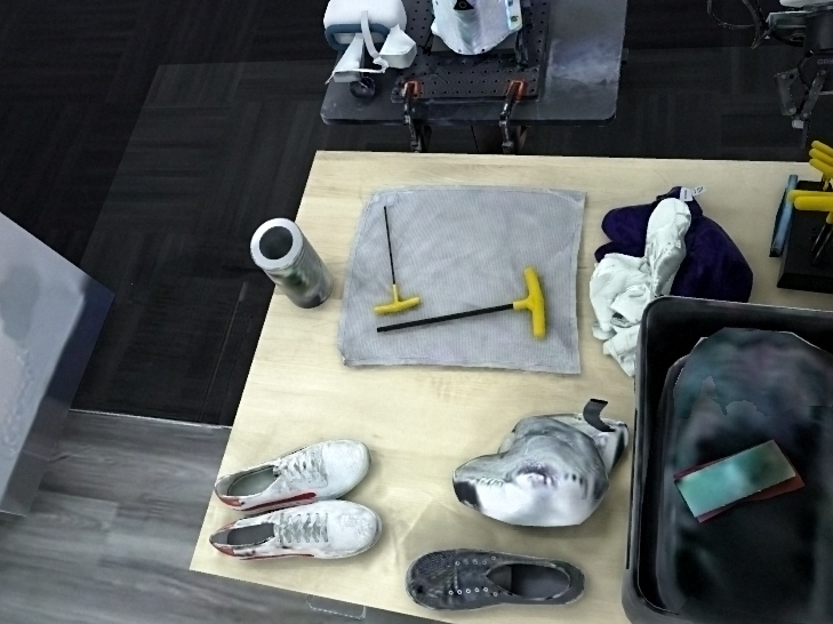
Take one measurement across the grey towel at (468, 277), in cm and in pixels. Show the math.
Actual size ≈ 40.8 cm
Edges: (346, 273), (575, 281)
Size in pixels = sqrt((575 - 346)^2 + (281 - 273)^2) = 229 px
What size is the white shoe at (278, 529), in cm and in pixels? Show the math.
Actual size ≈ 24.6 cm
Edges: (214, 531), (381, 528)
Size in pixels = sqrt((381 - 214)^2 + (531 - 528)^2) = 167 px
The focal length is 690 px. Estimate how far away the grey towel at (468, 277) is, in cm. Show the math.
Distance from the camera = focal length * actual size / size in pixels = 690 * 40.8 / 229 = 122.9 cm
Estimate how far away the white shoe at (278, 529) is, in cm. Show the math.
Distance from the camera = focal length * actual size / size in pixels = 690 * 24.6 / 167 = 101.6 cm
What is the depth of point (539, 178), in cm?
125.9
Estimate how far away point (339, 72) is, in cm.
141.9
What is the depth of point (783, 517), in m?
0.671
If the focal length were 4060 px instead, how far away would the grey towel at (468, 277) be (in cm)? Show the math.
Distance from the camera = focal length * actual size / size in pixels = 4060 * 40.8 / 229 = 723.4 cm
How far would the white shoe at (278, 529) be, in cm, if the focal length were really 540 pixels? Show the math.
Distance from the camera = focal length * actual size / size in pixels = 540 * 24.6 / 167 = 79.5 cm
